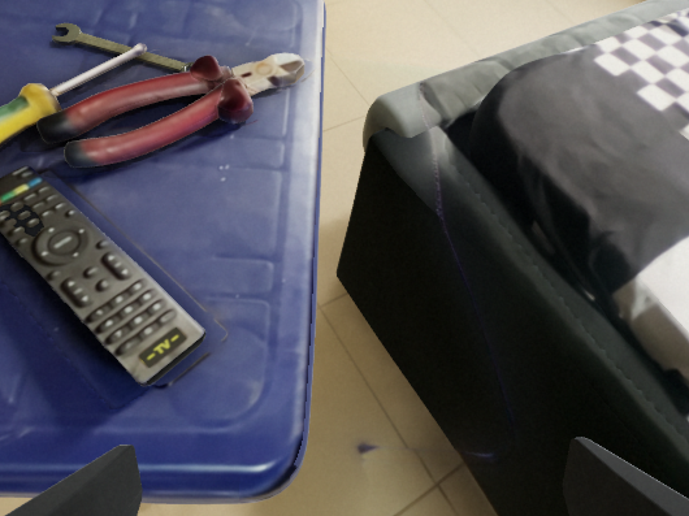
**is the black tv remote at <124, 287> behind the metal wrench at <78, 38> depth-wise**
nope

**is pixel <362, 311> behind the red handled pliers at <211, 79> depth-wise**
yep

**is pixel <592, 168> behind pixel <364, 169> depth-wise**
nope

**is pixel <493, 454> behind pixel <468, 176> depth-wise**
yep

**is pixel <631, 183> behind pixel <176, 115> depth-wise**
yep

